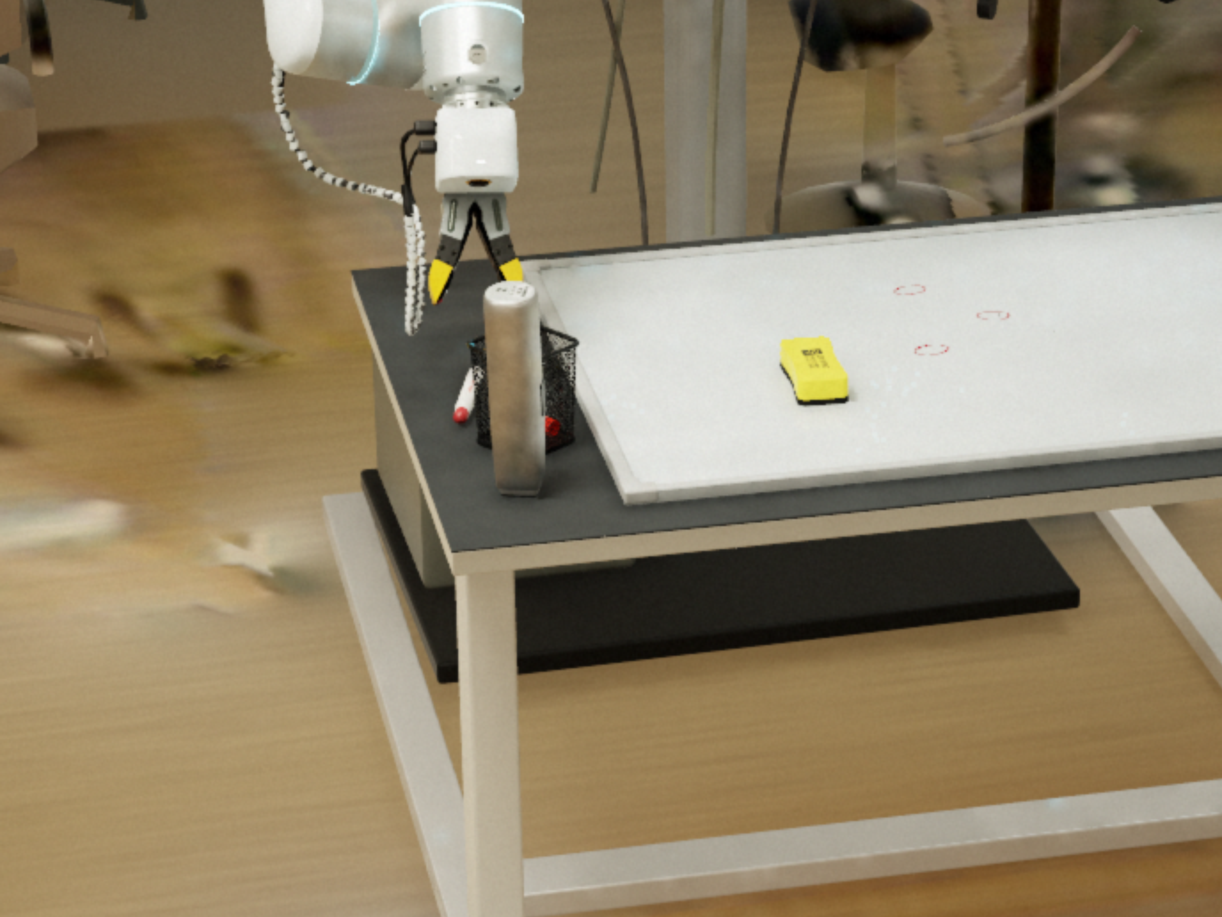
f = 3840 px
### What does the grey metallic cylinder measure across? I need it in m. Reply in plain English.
Measured across, the grey metallic cylinder comes to 0.05m.

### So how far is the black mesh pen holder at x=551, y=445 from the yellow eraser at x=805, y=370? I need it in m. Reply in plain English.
The real-world distance between the black mesh pen holder at x=551, y=445 and the yellow eraser at x=805, y=370 is approximately 0.27m.

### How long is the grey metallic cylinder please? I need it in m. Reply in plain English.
The overall length of the grey metallic cylinder works out to 0.21m.

